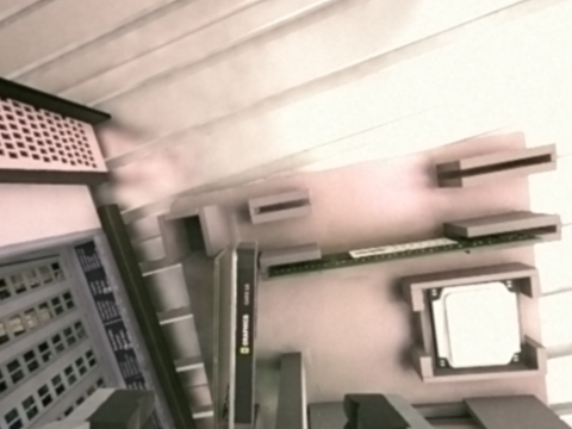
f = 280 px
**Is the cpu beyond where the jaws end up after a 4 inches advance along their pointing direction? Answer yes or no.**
No

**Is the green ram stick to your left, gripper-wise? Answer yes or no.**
No

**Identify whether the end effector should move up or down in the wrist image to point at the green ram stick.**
Aiming the end effector at the green ram stick requires, in the camera image, a move up.

